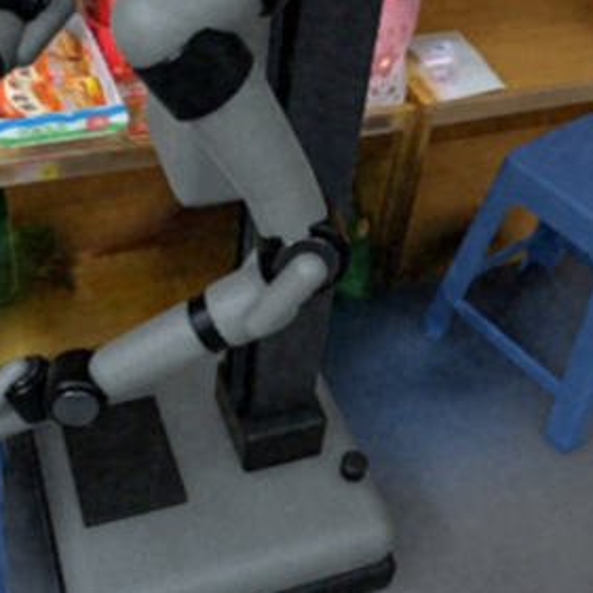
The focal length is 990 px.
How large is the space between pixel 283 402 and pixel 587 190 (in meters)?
0.642

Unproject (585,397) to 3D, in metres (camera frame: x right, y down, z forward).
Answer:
(0.506, 0.174, 1.762)

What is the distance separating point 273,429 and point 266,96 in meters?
0.730

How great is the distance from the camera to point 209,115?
81.0 centimetres

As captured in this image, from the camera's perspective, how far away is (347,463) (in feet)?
4.927

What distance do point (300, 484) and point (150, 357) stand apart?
57.9cm

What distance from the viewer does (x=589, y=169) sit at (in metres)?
1.709

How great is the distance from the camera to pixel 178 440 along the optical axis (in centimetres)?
153.6

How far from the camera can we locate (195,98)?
0.791m

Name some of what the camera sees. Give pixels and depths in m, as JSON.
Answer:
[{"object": "white packet", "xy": [444, 60], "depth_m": 1.854}]

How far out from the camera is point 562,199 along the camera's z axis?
1.653 meters

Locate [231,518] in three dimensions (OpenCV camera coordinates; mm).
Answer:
(-94, 314, 1451)

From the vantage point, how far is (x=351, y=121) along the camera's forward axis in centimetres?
112.2

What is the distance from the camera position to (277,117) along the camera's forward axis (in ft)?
2.764

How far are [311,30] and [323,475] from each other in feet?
2.438
